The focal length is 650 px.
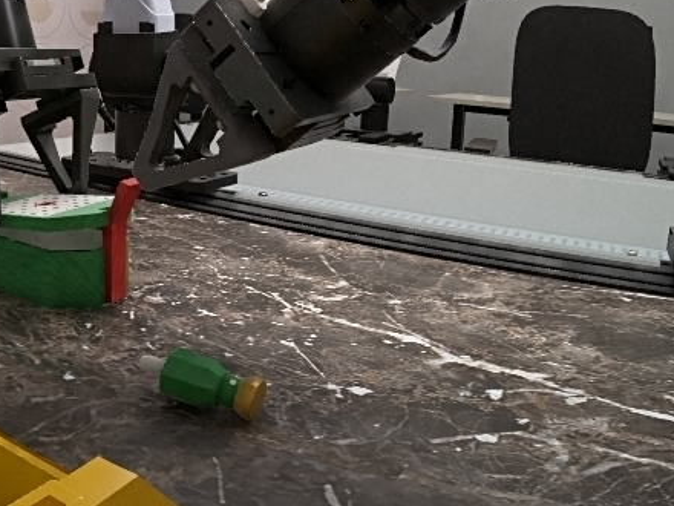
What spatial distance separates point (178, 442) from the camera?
0.784ft

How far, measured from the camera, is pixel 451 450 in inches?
9.90

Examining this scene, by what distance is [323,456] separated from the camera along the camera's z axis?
24.2 centimetres

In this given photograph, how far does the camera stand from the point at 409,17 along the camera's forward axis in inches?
9.82

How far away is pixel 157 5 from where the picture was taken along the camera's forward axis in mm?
565

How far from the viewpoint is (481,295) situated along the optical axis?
1.395ft

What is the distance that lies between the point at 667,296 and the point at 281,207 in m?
0.347

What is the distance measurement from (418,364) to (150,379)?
0.425 ft

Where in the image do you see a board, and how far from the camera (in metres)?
[26, 212], 0.337 metres

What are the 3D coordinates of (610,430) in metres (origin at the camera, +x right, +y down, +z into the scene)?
(0.121, 0.080, 0.266)

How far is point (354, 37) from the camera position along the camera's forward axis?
253mm

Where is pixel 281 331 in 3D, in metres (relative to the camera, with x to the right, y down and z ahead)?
(-0.029, 0.042, 0.349)

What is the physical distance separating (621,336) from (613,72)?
1734 mm

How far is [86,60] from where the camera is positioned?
94.3 cm

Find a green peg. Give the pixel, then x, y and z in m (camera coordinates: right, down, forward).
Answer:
[186, 374], at (-0.059, 0.050, 0.257)

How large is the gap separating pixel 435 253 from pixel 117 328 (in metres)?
0.257
